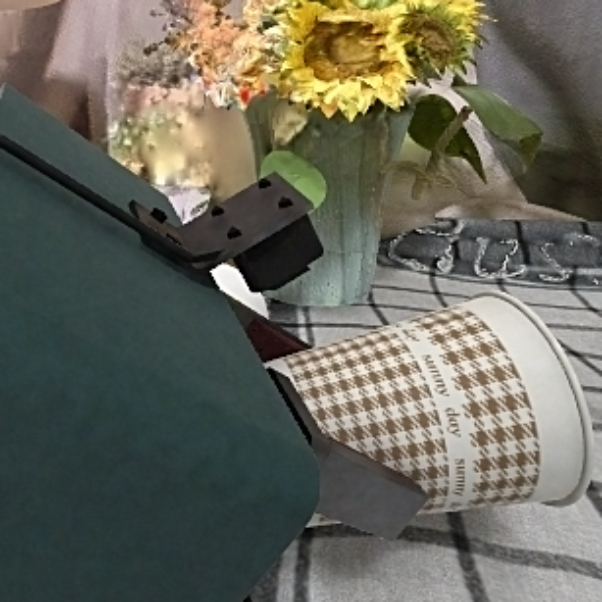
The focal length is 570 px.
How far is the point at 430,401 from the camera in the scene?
196mm

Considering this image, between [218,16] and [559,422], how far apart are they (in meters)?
0.322

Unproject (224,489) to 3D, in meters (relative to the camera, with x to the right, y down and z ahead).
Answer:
(-0.012, 0.028, 0.096)

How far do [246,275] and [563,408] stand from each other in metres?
0.111

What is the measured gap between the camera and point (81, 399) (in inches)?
3.07

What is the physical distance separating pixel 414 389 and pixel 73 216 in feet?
0.403

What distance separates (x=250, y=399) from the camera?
0.111 m

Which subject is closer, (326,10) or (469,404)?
(469,404)

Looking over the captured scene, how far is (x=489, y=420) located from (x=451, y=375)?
0.016 meters

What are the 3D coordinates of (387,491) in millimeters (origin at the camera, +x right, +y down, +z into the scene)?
(23, 51, 180)

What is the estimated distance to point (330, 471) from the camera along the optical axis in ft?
0.542

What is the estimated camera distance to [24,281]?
3.18 inches

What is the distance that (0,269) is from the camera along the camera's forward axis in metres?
0.078

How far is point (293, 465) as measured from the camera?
106 mm

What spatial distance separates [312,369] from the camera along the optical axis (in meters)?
0.202

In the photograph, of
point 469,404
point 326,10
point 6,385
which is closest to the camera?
point 6,385

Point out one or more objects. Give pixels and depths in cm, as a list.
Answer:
- sunflower vase (314,61): 36.3 cm

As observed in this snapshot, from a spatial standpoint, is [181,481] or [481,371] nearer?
[181,481]
